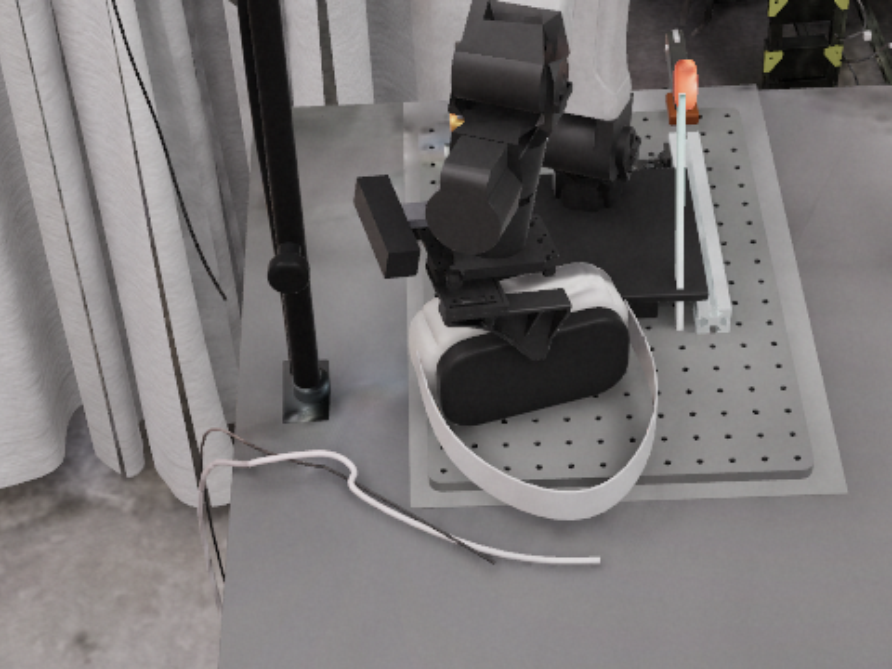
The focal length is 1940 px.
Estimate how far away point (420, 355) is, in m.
1.565
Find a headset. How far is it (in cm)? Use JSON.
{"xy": [595, 359], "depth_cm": 157.1}
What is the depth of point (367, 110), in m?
1.918
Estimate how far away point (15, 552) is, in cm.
285.1
